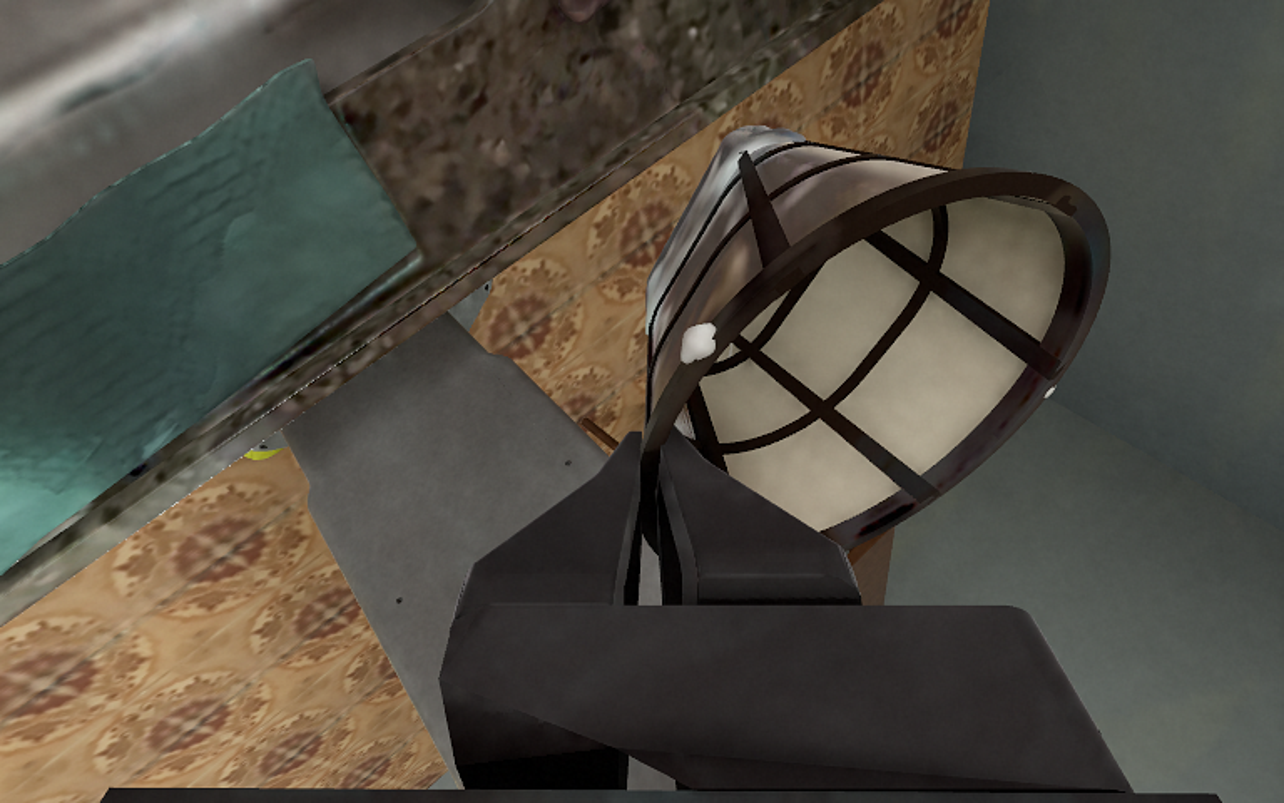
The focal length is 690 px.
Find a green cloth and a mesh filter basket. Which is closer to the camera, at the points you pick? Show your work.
Green cloth: pixel (296, 223), depth: about 37.1 cm
Mesh filter basket: pixel (830, 343), depth: about 21.2 cm
Comparison: 21.2 < 37.1
Closer: mesh filter basket
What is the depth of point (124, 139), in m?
0.37
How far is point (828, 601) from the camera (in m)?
0.09
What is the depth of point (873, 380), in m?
0.21
